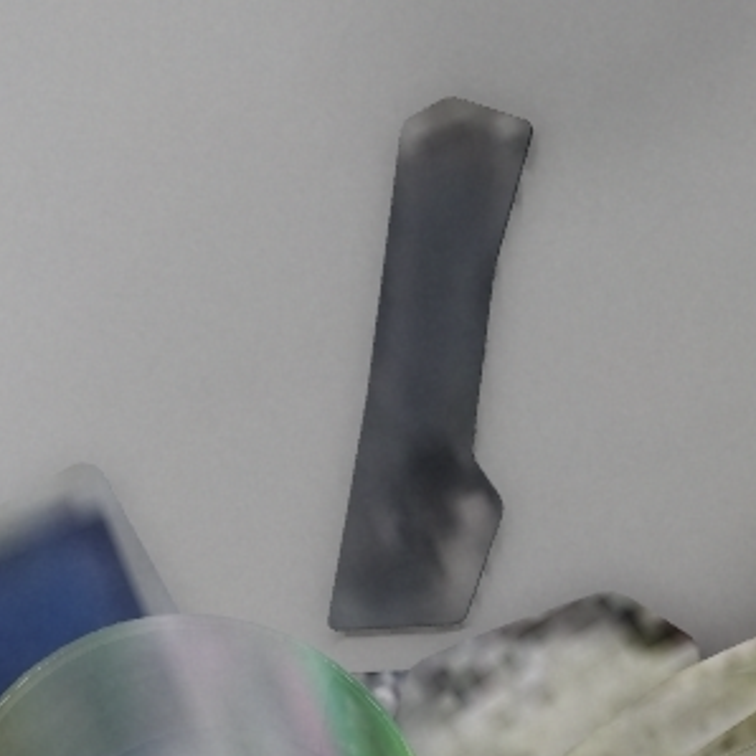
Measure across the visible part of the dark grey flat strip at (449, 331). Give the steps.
True size ≈ 11.7 cm
Edge pixels: (406, 626), (483, 106)
Size in the image = sqrt((483 - 406)^2 + (626 - 106)^2) = 526 px
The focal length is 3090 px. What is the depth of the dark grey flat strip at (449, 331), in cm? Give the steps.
Distance = focal length * true size / size in the image = 3090 * 11.7 / 526 = 68.7 cm
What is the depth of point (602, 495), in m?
0.660
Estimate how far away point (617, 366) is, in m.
0.666
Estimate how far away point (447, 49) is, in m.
0.687
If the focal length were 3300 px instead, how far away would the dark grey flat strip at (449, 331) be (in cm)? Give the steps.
Distance = focal length * true size / size in the image = 3300 * 11.7 / 526 = 73.4 cm
